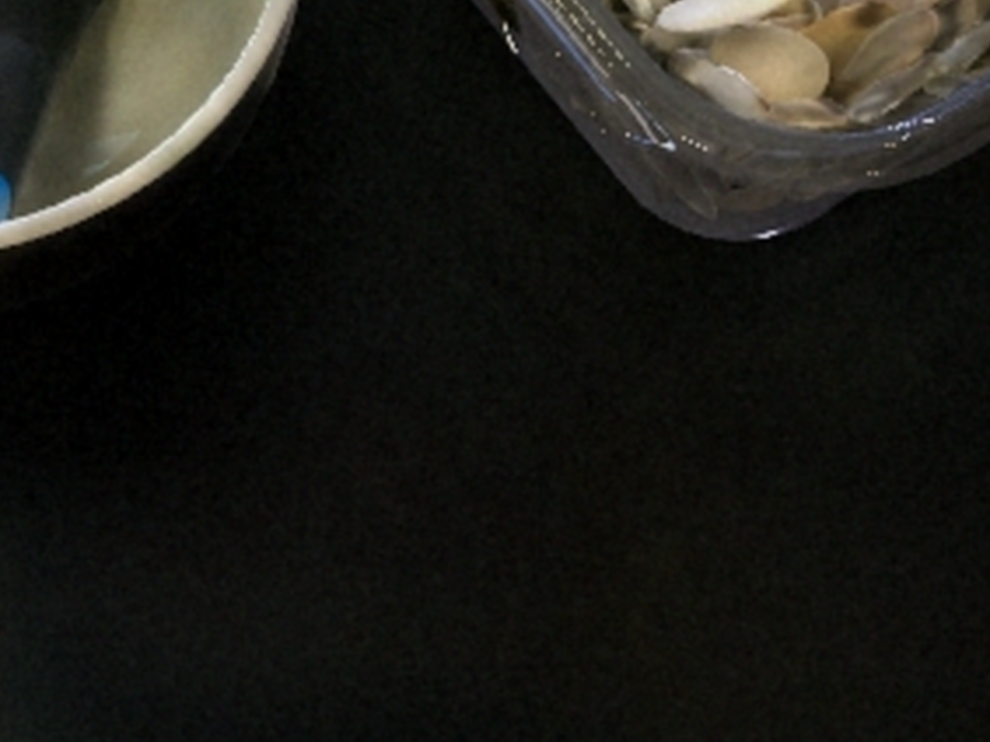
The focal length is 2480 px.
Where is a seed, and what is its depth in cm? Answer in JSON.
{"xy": [785, 61], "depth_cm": 36.7}
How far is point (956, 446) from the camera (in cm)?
39.3
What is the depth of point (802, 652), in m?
0.381
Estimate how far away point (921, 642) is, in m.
0.382
